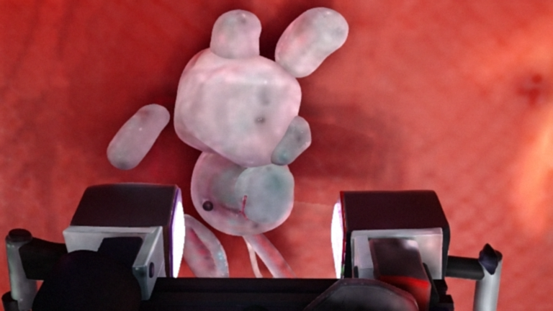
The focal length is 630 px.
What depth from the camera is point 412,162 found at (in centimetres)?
22.8

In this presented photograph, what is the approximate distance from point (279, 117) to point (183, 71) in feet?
0.109

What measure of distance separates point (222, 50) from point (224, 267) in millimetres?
77

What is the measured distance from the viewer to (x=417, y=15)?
0.680 ft

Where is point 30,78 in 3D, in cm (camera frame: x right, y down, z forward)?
(-8.4, -2.6, 21.4)

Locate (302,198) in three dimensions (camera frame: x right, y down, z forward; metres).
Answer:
(0.010, 0.016, 0.233)

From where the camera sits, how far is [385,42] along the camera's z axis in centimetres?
21.1

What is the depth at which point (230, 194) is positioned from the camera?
19.6cm

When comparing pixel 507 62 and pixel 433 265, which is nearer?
pixel 433 265

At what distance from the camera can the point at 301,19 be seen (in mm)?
188

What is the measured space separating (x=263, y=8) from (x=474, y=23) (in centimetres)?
7.0

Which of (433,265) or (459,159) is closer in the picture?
(433,265)

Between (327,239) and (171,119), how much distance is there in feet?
0.246

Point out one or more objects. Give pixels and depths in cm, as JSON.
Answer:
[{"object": "pink plush bunny", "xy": [236, 83], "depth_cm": 18.1}]

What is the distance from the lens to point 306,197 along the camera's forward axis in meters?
0.233

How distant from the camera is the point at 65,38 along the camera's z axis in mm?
209

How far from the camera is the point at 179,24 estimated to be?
20.8cm
